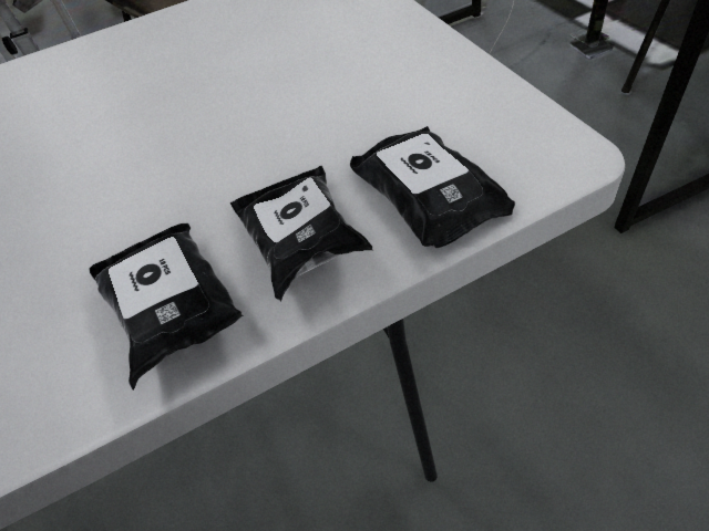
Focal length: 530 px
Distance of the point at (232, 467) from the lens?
1.106 meters.
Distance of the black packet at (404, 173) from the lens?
0.440 meters.
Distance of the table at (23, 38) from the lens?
1.270 meters.
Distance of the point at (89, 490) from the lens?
1.115 meters.
